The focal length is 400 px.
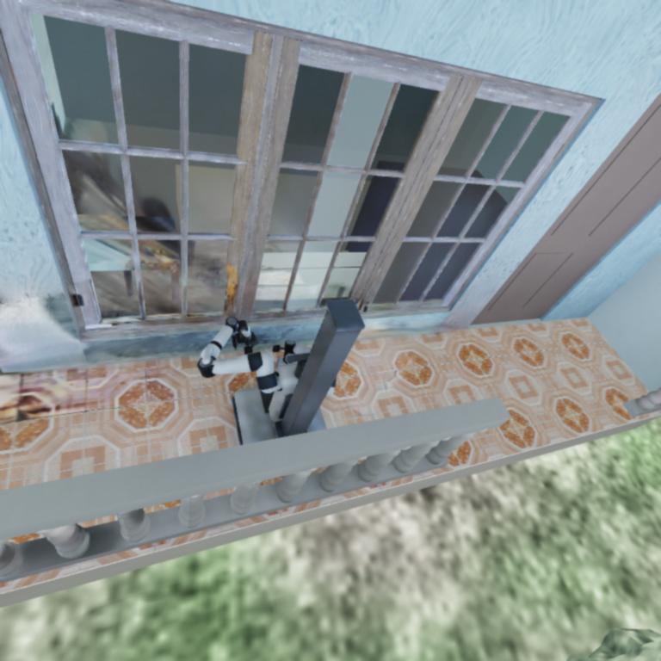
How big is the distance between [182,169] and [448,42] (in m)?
1.135

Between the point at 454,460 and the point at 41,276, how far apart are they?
8.076ft

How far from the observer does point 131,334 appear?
87.51 inches

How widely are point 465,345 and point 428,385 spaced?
60.4 centimetres

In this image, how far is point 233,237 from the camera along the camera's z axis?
193.9 cm

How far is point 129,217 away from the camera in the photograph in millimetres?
1692

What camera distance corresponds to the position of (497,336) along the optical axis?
11.270 ft

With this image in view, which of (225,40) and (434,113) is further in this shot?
(434,113)

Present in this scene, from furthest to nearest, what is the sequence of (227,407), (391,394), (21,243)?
(391,394) > (227,407) > (21,243)

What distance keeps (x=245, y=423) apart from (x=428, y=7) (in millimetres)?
1957

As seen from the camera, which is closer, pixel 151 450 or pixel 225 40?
pixel 225 40

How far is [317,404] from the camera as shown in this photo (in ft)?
5.870

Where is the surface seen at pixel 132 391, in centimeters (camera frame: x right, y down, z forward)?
(-112.4, 34.5, 226.1)

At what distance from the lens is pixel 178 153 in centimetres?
155.2

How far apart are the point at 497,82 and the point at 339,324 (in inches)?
51.99

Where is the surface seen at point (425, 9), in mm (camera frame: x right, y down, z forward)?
(333, -1124, 1392)

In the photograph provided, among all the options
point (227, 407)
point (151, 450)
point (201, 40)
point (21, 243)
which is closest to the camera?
point (201, 40)

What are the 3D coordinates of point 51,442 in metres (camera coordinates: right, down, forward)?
(-1.397, 0.562, 1.987)

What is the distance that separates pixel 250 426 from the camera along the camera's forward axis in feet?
6.965

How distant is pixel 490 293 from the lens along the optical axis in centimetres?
305.5

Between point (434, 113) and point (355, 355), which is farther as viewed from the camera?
point (355, 355)

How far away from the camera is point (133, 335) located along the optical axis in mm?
2225

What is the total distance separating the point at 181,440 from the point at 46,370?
850mm
